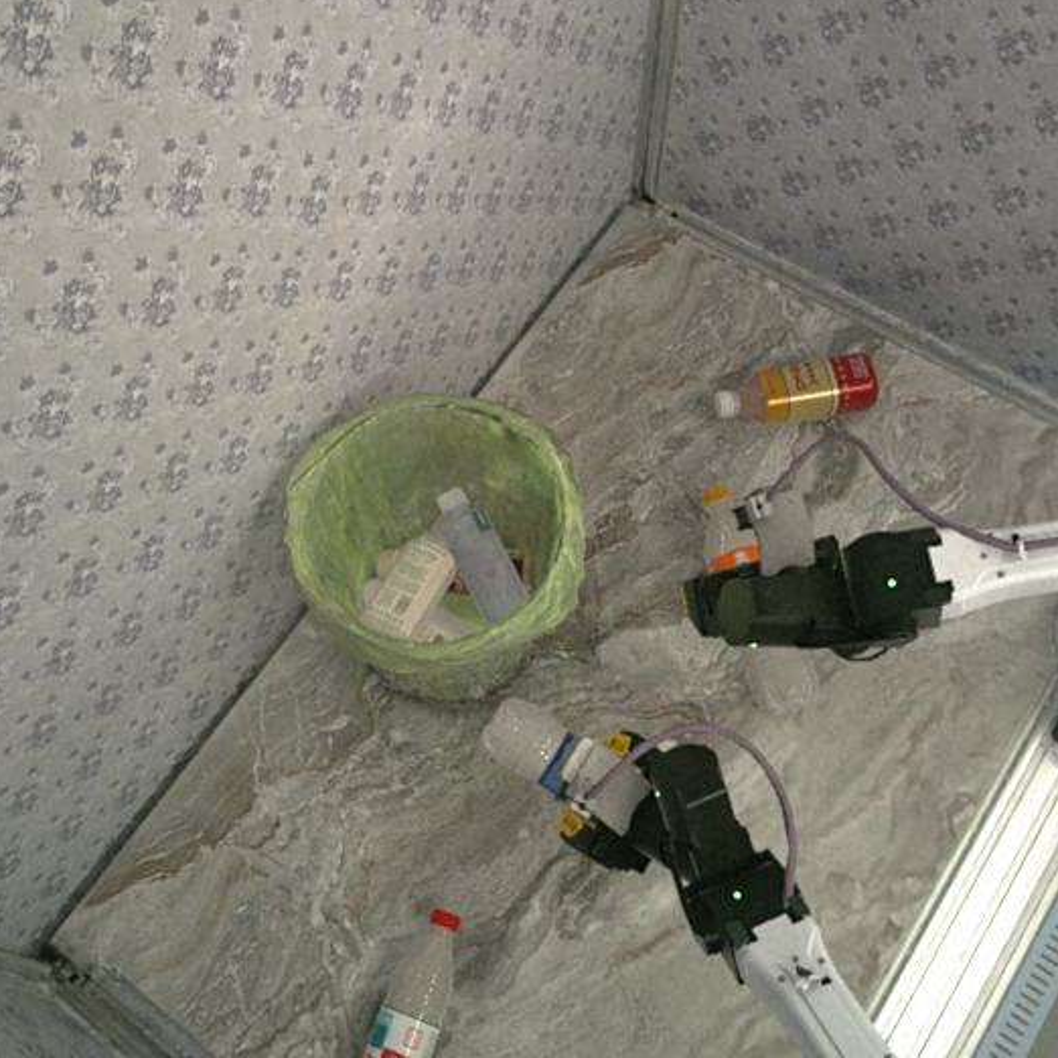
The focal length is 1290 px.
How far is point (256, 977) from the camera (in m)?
1.307
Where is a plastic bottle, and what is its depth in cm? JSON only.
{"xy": [809, 382], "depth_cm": 148.3}
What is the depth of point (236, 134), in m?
0.908
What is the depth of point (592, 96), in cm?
143.5
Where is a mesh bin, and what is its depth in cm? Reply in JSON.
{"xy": [493, 694], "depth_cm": 141.3}
